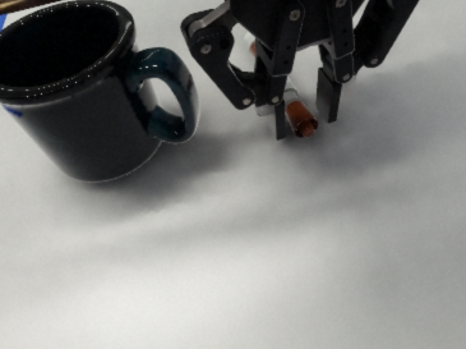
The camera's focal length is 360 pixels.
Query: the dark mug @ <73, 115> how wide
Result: 129 mm.
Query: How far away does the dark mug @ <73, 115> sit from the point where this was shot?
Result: 216 mm.
